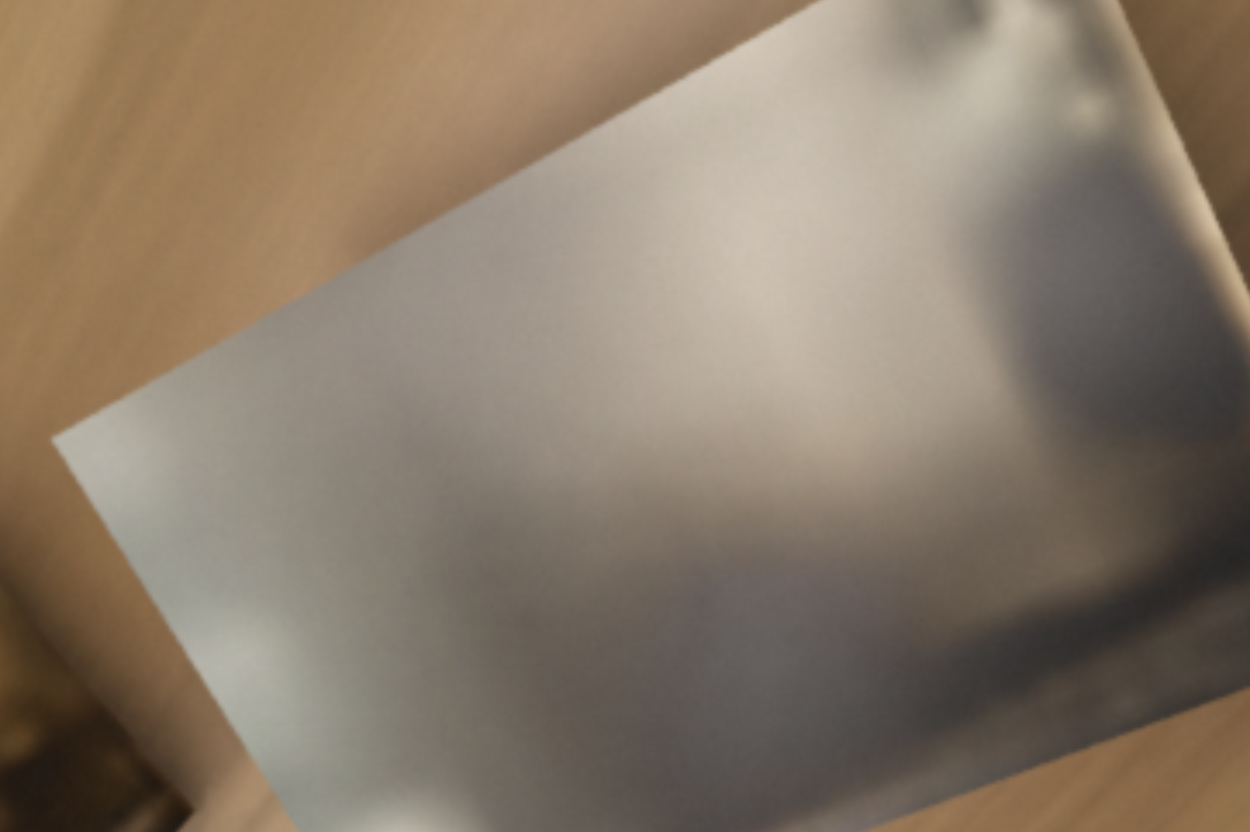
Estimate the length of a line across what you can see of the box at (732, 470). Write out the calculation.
Real size ~ 14.2 cm
Edges: (217, 701), (1228, 249)
Size in the image = sqrt((1228 - 217)**2 + (701 - 249)**2) = 1107 px
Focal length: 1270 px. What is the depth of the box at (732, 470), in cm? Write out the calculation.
Distance = focal length * real size / size in the image = 1270 * 14.2 / 1107 = 16.3 cm
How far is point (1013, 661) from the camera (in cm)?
15.6
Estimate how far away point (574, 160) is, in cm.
14.8
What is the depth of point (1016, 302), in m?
0.144
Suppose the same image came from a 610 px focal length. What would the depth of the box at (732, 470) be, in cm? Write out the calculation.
Distance = focal length * real size / size in the image = 610 * 14.2 / 1107 = 7.8 cm
